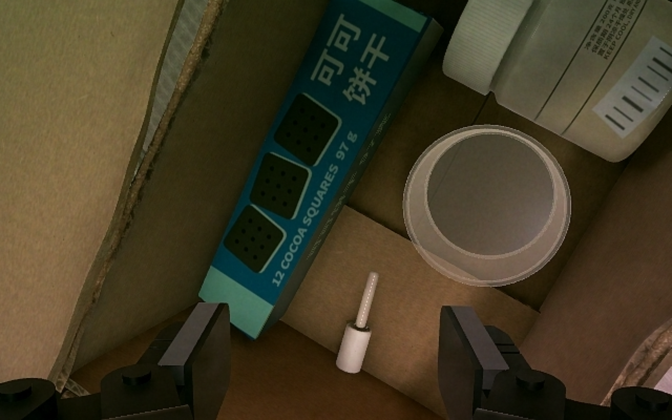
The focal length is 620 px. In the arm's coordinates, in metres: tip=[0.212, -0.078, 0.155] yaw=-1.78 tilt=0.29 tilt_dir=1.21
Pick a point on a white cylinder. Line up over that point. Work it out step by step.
White cylinder: at (364, 313)
Going straight down, the gripper lands at: (447, 204)
Error right in the image ≈ -0.047 m
Error up in the image ≈ -0.069 m
Image right, in the arm's axes = (cos(yaw), sin(yaw)) = (cos(-1.78), sin(-1.78)) = (-0.208, -0.978)
Image up, in the arm's axes = (-sin(yaw), cos(yaw)) = (0.978, -0.208)
Move = error right × image right + error up × image up = -0.047 × (-0.208, -0.978) + (-0.069) × (0.978, -0.208) = (-0.058, 0.060) m
New position = tip + move = (0.212, -0.078) + (-0.058, 0.060) = (0.154, -0.018) m
Length of the move = √((-0.058)² + 0.060²) = 0.083 m
Lined up before the move (within 0.02 m)? 0.083 ≥ 0.02, so no
